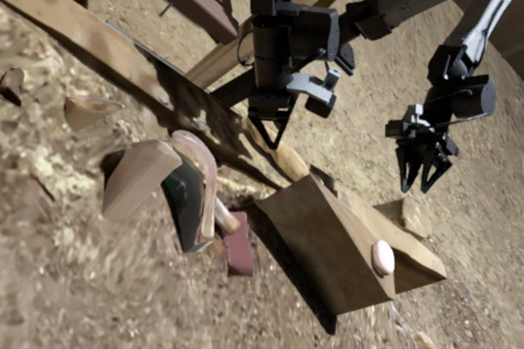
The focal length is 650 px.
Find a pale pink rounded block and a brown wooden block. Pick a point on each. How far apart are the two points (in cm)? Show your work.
Pale pink rounded block: pixel (387, 268), depth ≈ 113.0 cm
Brown wooden block: pixel (350, 284), depth ≈ 115.5 cm
Difference in the image plane ≈ 6.8 cm
Depth difference = 115.5 - 113.0 = 2.5 cm
Total distance = sqrt(difference in the image plane^2 + depth difference^2) = sqrt(6.8^2 + 2.5^2) = 7.2 cm
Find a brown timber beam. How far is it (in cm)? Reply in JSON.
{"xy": [170, 95], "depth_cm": 95.9}
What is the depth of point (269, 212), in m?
1.111
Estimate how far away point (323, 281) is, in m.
1.170
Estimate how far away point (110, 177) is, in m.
0.839
